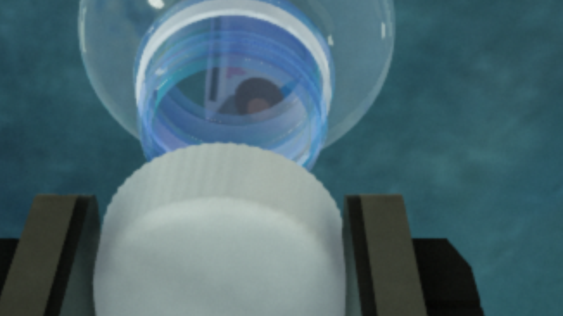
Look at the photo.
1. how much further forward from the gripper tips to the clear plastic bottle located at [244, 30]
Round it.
4 centimetres.
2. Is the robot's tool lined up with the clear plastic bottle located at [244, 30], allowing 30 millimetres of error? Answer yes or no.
Yes.
